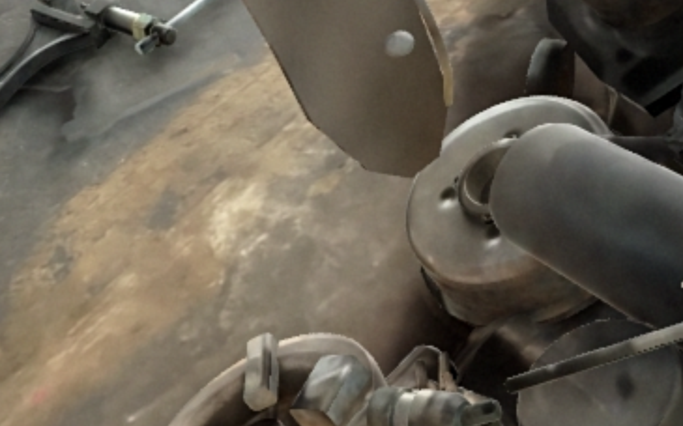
the spot at pixel (246, 421) distance from viewpoint - 61 centimetres
distance from camera to the spot at pixel (508, 232) - 56 centimetres
camera range to the spot at pixel (609, 161) - 54 centimetres
d(the spot at pixel (508, 232), the spot at pixel (526, 335)) - 7 centimetres
farther from camera (the spot at pixel (650, 230) vs the spot at pixel (494, 228)) - the spot at pixel (494, 228)
the spot at pixel (526, 335) depth from viewpoint - 61 centimetres
distance from camera to the spot at pixel (375, 141) - 58 centimetres
